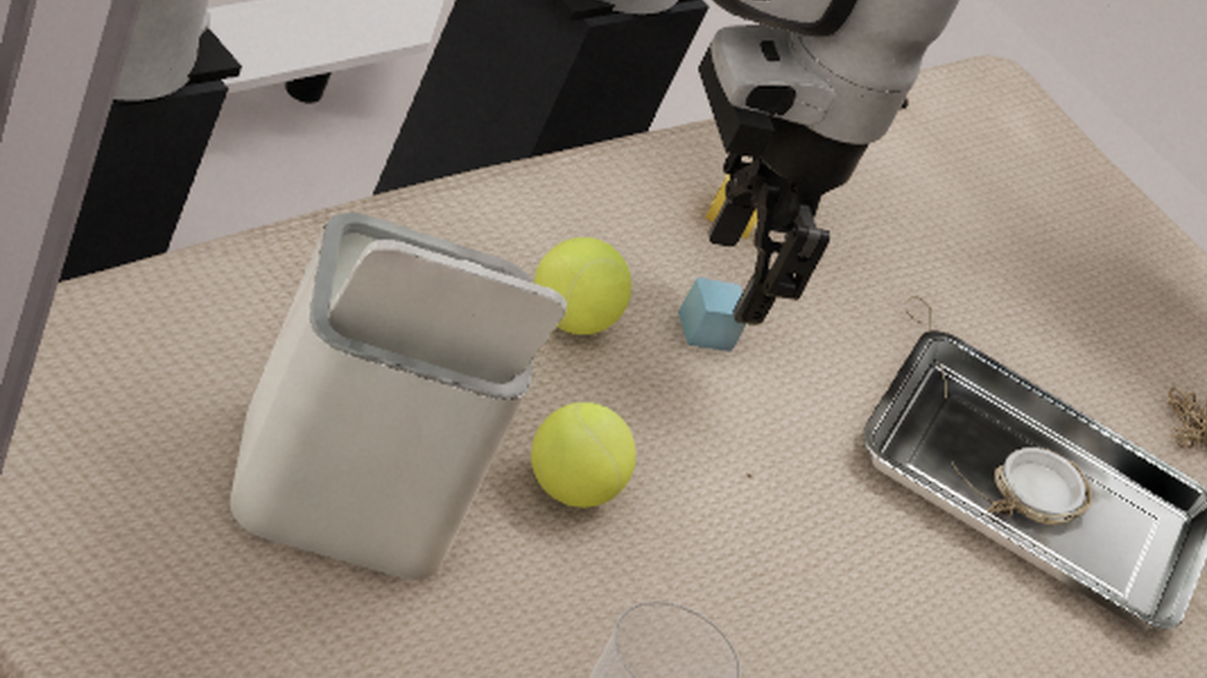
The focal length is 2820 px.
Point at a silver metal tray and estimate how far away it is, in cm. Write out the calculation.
Position in the image: (1149, 584)
Endpoints: (890, 386), (1199, 574)
Apparent span = sqrt((1199 - 890)^2 + (574 - 386)^2) = 362 px
Physical span ≈ 25.6 cm
Distance = focal length * physical span / apparent span = 2820 * 25.6 / 362 = 199.4 cm
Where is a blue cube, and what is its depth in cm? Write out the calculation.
Position in the image: (710, 326)
Endpoints: (707, 347), (718, 280)
Apparent span = sqrt((718 - 707)^2 + (347 - 280)^2) = 68 px
Physical span ≈ 4.8 cm
Distance = focal length * physical span / apparent span = 2820 * 4.8 / 68 = 199.1 cm
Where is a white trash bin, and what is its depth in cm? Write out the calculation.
Position in the image: (371, 331)
Endpoints: (324, 555), (455, 244)
Apparent span = sqrt((455 - 324)^2 + (555 - 244)^2) = 337 px
Physical span ≈ 20.2 cm
Distance = focal length * physical span / apparent span = 2820 * 20.2 / 337 = 169.0 cm
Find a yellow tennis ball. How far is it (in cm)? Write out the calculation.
Position in the image: (566, 462)
Endpoints: (583, 402), (583, 508)
Apparent span = 508 - 402 = 106 px
Physical span ≈ 6.8 cm
Distance = focal length * physical span / apparent span = 2820 * 6.8 / 106 = 180.9 cm
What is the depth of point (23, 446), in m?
1.667
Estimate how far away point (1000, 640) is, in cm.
188.9
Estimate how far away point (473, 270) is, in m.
1.562
